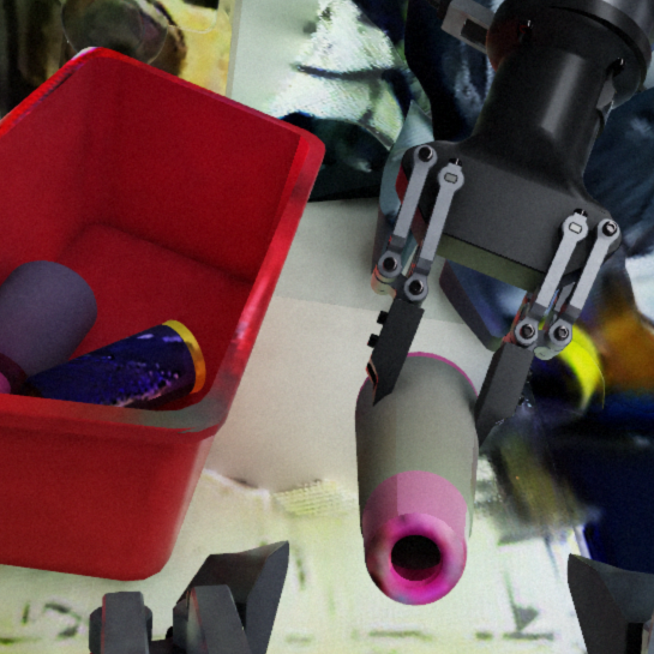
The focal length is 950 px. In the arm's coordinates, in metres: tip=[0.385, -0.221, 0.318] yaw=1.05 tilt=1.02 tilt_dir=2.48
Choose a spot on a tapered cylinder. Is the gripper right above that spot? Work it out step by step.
Tapered cylinder: pixel (397, 437)
Going straight down, the gripper lands: below the picture
Error right in the picture ≈ -0.003 m
Error up in the picture ≈ 0.067 m
Picture right, in the arm's axes = (cos(yaw), sin(yaw)) = (cos(1.05), sin(1.05)) = (0.498, 0.867)
Picture up, in the arm's axes = (-sin(yaw), cos(yaw)) = (-0.867, 0.498)
Move = error right × picture right + error up × picture up = -0.003 × (0.498, 0.867) + 0.067 × (-0.867, 0.498) = (-0.060, 0.031) m
Goal = tip + move = (0.385, -0.221) + (-0.060, 0.031) = (0.325, -0.190) m
Distance to move = √((-0.060)² + 0.031²) = 0.068 m
Lined up (within 0.02 m)? 0.068 ≥ 0.02, so no
